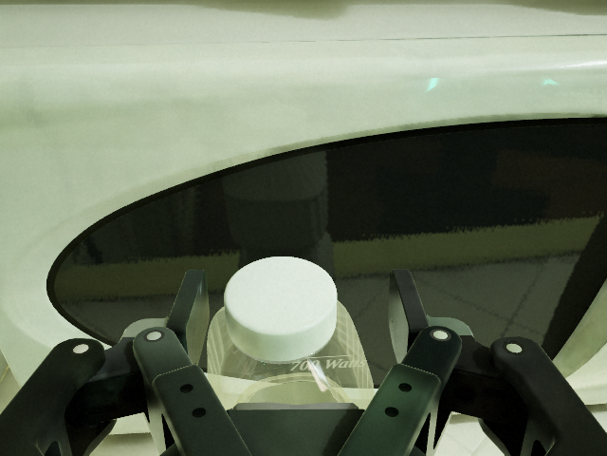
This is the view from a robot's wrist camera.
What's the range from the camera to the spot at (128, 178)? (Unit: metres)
0.253
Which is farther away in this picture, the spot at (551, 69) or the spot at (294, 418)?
spot at (551, 69)
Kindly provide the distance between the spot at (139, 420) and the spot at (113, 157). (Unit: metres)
0.189
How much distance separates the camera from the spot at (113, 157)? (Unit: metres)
0.247
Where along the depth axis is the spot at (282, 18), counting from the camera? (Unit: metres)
0.278
